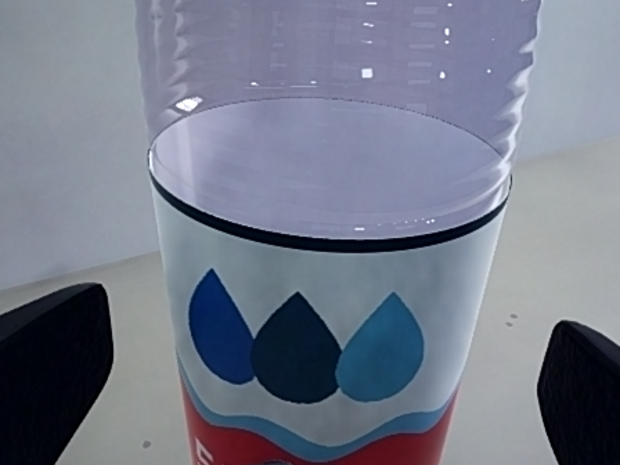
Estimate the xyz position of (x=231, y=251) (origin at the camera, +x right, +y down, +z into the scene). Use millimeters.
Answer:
(-11, 3, 78)

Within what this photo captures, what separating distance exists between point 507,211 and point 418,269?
330mm

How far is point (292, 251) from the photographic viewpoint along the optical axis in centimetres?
7.4

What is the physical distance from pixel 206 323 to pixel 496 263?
265 millimetres

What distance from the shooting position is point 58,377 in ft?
0.348

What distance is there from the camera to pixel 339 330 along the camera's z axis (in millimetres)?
80

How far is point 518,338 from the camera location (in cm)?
26.0

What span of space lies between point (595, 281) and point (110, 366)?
0.278 m

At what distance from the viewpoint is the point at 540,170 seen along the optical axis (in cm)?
44.9

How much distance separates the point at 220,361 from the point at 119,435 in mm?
140

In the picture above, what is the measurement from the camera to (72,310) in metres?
0.108

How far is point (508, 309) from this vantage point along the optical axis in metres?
0.281

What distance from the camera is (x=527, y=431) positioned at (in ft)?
0.686

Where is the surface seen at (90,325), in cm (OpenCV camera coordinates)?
(-4.5, 2.0, 11.6)

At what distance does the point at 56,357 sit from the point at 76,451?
118 millimetres

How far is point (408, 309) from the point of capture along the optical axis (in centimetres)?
8.1

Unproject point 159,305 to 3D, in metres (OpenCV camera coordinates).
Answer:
(-0.073, 0.037, 0.277)
